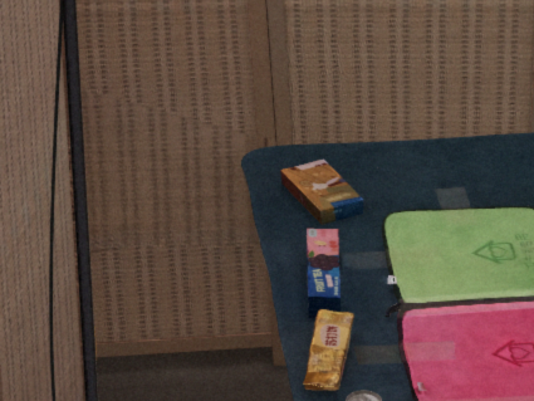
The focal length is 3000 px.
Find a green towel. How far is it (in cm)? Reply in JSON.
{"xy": [522, 248], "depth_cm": 509.6}
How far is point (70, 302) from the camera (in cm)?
525.4
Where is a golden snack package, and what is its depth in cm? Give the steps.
Pixel: (338, 338)
Edge pixels: (310, 347), (346, 354)
Span in pixels = sqrt((346 - 310)**2 + (354 - 347)**2) = 37 px
Physical span ~ 5.9 cm
Distance from the camera = focal length * physical span / span in pixels = 3000 * 5.9 / 37 = 478.4 cm
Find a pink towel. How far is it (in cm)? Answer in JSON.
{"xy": [522, 331], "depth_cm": 489.1}
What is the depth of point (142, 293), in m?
5.913
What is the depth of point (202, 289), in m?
5.927
